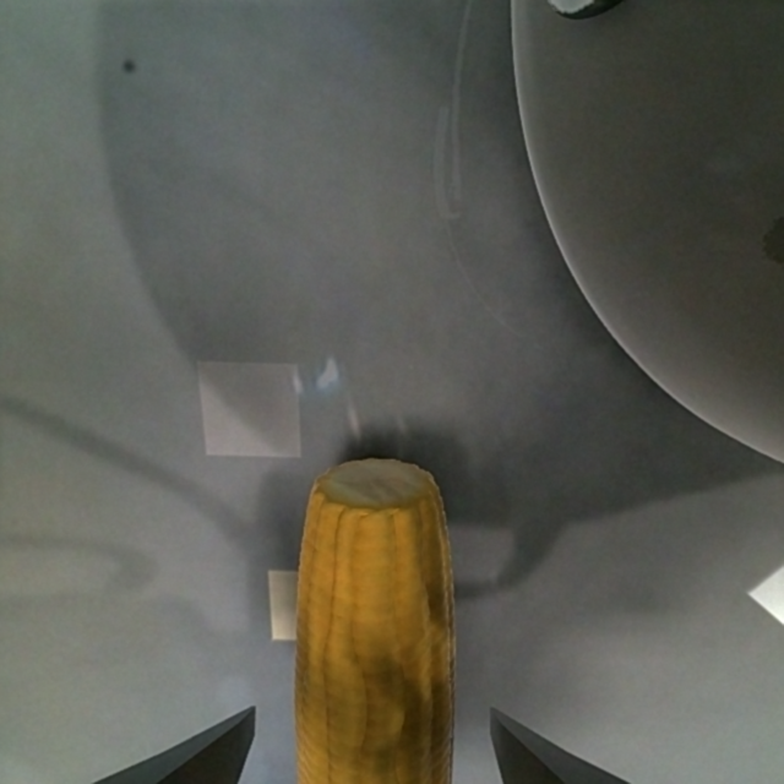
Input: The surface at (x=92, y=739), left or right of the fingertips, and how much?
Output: Left 0.128 m
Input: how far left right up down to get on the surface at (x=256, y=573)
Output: Left 0.046 m, up 0.044 m
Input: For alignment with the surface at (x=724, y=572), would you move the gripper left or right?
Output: Right
